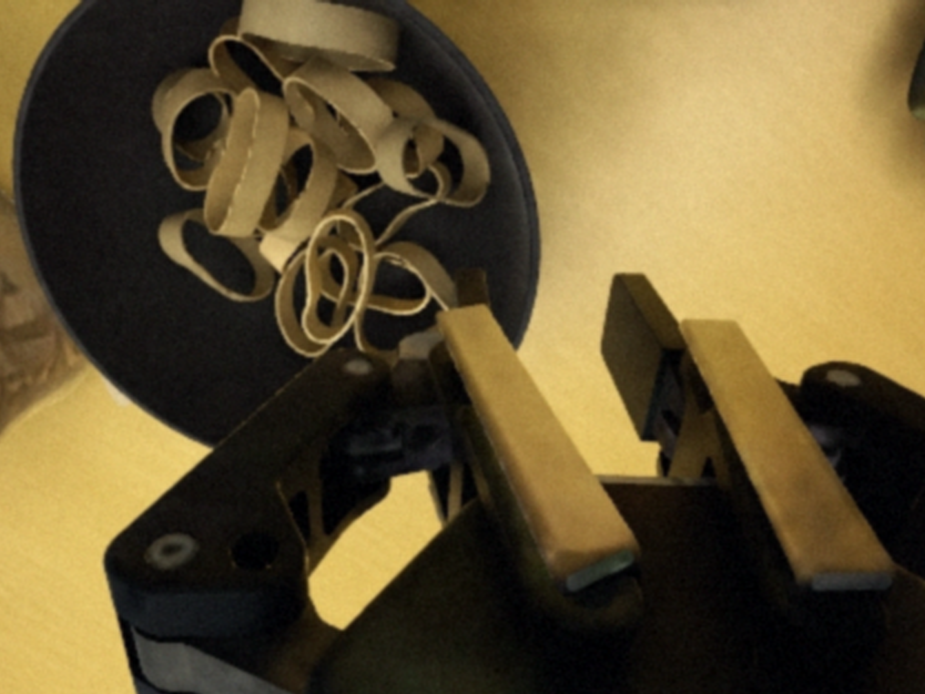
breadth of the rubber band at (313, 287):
25 millimeters
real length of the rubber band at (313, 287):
50 millimeters
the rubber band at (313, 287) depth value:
261 millimeters
